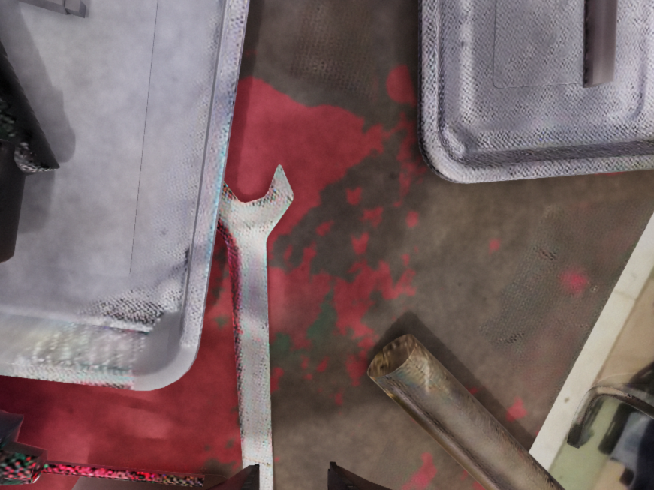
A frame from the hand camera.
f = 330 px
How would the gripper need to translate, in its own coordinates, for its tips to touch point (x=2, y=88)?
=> left by 15.3 centimeters, up by 19.0 centimeters and forward by 1.9 centimeters
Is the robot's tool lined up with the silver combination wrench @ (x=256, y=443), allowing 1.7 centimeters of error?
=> no
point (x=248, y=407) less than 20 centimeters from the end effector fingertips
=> yes
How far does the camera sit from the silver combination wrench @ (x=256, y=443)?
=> 24.3 centimeters
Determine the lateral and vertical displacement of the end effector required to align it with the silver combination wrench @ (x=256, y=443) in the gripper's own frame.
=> left by 2.3 centimeters and down by 3.3 centimeters
